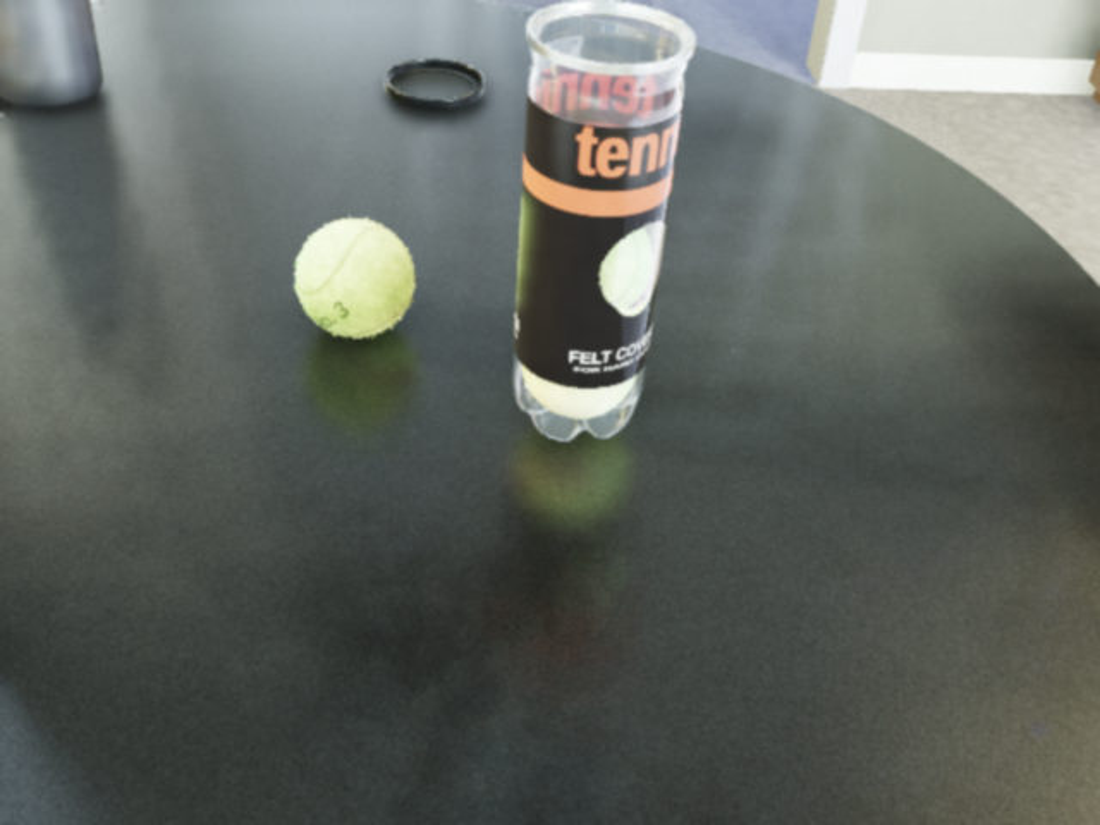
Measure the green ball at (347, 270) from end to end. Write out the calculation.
Actual span: about 6.9 cm
Opposite edges: (311, 234), (397, 319)
Span in pixels = sqrt((397 - 311)^2 + (319 - 234)^2) = 121 px
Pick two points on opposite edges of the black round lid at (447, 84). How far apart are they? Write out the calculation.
Actual span: about 8.1 cm
Opposite edges: (385, 84), (484, 84)
Span in pixels = 484 - 385 = 99 px
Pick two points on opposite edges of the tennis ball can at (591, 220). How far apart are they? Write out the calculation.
Actual span: about 6.9 cm
Opposite edges: (521, 218), (665, 224)
Span in pixels = sqrt((665 - 521)^2 + (224 - 218)^2) = 144 px
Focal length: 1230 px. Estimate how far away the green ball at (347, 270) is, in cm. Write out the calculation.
Depth = focal length * actual span / span in pixels = 1230 * 6.9 / 121 = 70.1 cm
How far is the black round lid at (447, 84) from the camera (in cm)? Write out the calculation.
Depth = focal length * actual span / span in pixels = 1230 * 8.1 / 99 = 100.6 cm
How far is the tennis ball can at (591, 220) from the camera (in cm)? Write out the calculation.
Depth = focal length * actual span / span in pixels = 1230 * 6.9 / 144 = 58.9 cm
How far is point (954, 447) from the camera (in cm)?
67.9
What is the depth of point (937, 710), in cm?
53.5
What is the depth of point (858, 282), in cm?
80.8
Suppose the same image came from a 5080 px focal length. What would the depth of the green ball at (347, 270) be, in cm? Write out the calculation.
Depth = focal length * actual span / span in pixels = 5080 * 6.9 / 121 = 289.7 cm
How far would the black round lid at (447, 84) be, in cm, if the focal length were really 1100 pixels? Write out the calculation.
Depth = focal length * actual span / span in pixels = 1100 * 8.1 / 99 = 90.0 cm
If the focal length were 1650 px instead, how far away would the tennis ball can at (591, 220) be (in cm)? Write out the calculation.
Depth = focal length * actual span / span in pixels = 1650 * 6.9 / 144 = 79.1 cm
